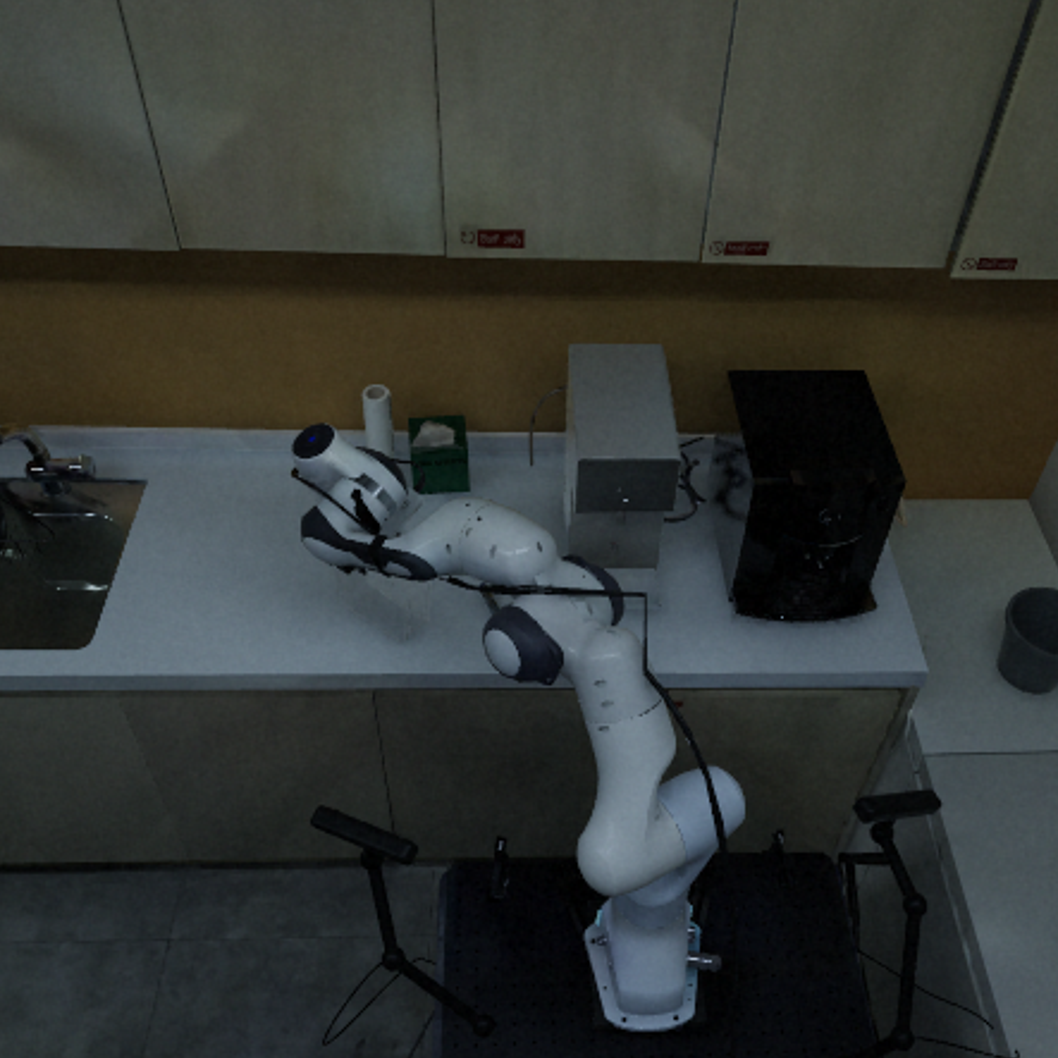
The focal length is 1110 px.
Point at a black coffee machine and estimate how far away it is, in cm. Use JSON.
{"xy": [820, 474], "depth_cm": 193.4}
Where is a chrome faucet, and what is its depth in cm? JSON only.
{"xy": [51, 483], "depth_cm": 224.1}
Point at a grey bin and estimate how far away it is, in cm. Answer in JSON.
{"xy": [1054, 643], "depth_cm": 228.8}
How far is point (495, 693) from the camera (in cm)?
210.7
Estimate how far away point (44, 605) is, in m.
2.332
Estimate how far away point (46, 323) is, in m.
2.139
